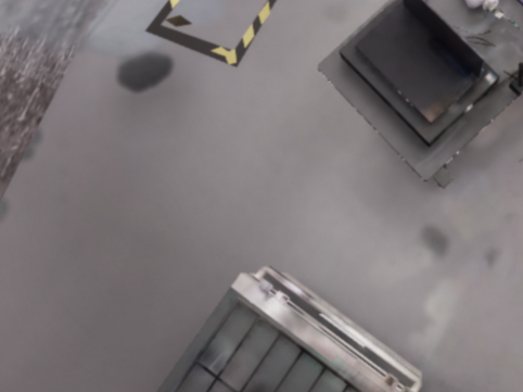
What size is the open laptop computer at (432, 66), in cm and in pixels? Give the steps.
Actual size: about 40.0 cm
Endpoints: (384, 18), (461, 95)
Apparent size = sqrt((461 - 384)^2 + (95 - 18)^2) = 109 px
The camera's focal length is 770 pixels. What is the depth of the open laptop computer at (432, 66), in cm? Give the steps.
Distance from the camera = focal length * actual size / apparent size = 770 * 40.0 / 109 = 282.6 cm
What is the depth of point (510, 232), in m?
3.559
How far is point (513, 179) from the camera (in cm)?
359.9
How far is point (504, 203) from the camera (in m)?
3.585
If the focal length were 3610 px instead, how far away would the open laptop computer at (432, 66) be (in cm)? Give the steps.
Distance from the camera = focal length * actual size / apparent size = 3610 * 40.0 / 109 = 1324.8 cm
